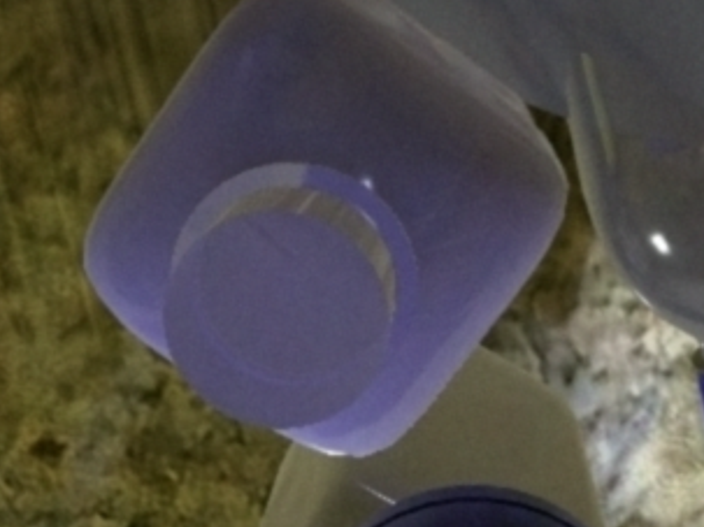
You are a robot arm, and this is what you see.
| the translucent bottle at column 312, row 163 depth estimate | 171 millimeters |
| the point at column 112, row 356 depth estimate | 341 millimeters |
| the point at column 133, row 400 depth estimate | 343 millimeters |
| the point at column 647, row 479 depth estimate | 338 millimeters |
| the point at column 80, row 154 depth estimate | 330 millimeters |
